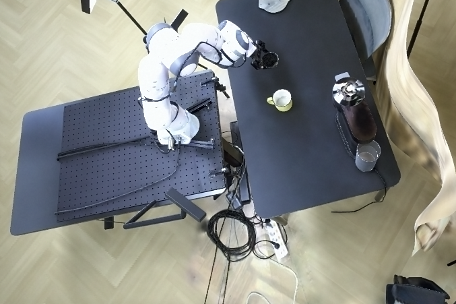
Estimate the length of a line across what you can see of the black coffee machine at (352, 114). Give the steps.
Physical size ≈ 31.4 cm
Edges: (340, 74), (362, 144)
Size in the image = √((362 − 340)² + (144 − 74)²) = 73 px
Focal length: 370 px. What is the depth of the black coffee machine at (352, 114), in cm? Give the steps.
Distance = focal length × physical size / size in the image = 370 × 31.4 / 73 = 159.2 cm
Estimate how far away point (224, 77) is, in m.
2.838
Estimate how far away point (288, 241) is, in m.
2.339
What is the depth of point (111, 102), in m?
2.044
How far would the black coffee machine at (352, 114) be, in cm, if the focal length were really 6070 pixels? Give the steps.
Distance = focal length × physical size / size in the image = 6070 × 31.4 / 73 = 2610.9 cm
